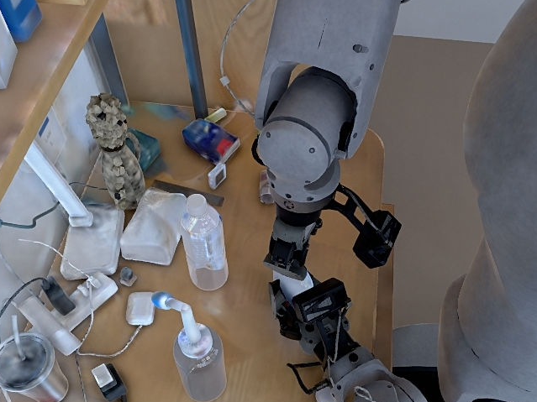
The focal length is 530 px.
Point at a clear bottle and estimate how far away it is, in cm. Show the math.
Pixel: (211, 258)
Opposite edges: (185, 251), (224, 243)
Span in the image = sqrt((224 - 185)^2 + (251 - 243)^2) = 40 px
Physical span ≈ 6.1 cm
Depth = focal length * physical span / span in the image = 530 * 6.1 / 40 = 80.8 cm
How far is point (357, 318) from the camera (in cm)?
87.0
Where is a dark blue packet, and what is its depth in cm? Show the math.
Pixel: (195, 134)
Opposite edges: (186, 126), (231, 153)
Span in the image = sqrt((231 - 186)^2 + (153 - 126)^2) = 52 px
Physical span ≈ 10.8 cm
Depth = focal length * physical span / span in the image = 530 * 10.8 / 52 = 110.1 cm
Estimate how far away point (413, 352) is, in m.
1.265
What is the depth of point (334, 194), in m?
0.585
